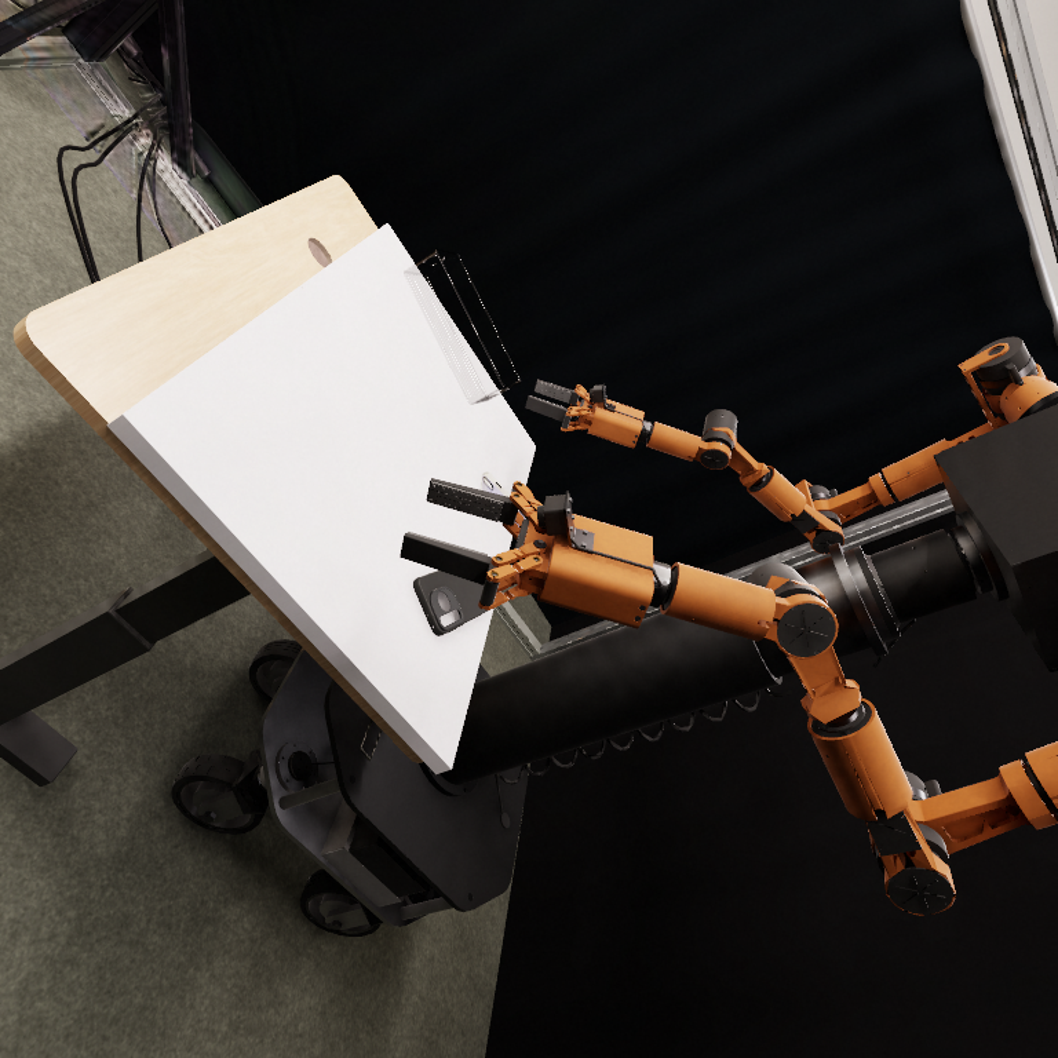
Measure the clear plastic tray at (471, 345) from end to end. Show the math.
Physical span ≈ 26.1 cm
Edges: (427, 256), (497, 396)
Span in pixels = √((497 − 427)² + (396 − 256)²) = 157 px
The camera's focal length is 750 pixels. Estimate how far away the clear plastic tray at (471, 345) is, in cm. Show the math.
Distance from the camera = focal length × physical span ÷ span in pixels = 750 × 26.1 ÷ 157 = 124.7 cm
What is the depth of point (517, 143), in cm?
209.4
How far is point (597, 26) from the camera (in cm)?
189.0
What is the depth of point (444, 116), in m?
2.056
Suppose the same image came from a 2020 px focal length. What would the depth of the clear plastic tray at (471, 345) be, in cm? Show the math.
Distance from the camera = focal length × physical span ÷ span in pixels = 2020 × 26.1 ÷ 157 = 335.8 cm
